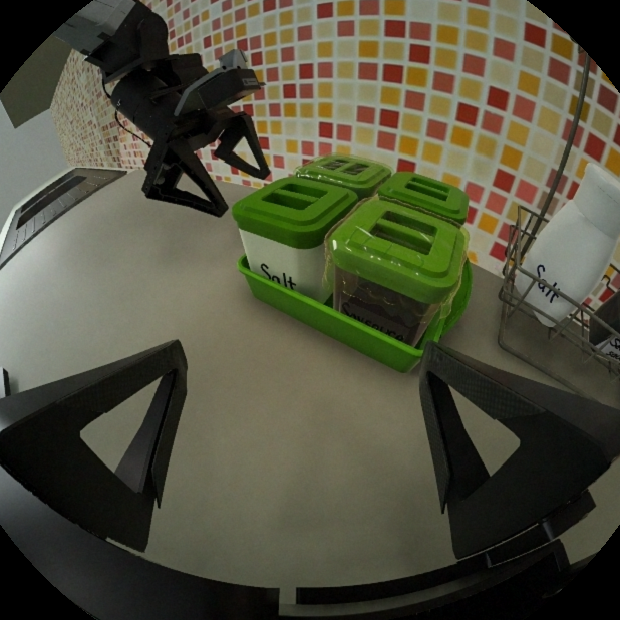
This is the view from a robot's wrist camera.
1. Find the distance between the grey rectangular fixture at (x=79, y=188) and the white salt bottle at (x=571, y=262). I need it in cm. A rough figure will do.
Somewhere around 110 cm.
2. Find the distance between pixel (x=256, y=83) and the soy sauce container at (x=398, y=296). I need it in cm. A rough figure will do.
Somewhere around 21 cm.
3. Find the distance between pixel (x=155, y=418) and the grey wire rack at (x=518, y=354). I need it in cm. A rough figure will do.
Somewhere around 25 cm.
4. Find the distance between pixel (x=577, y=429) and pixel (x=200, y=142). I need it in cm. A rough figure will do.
Somewhere around 33 cm.
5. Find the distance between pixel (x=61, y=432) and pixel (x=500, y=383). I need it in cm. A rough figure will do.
Somewhere around 10 cm.
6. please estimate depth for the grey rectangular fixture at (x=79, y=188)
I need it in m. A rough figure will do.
0.55 m, roughly.
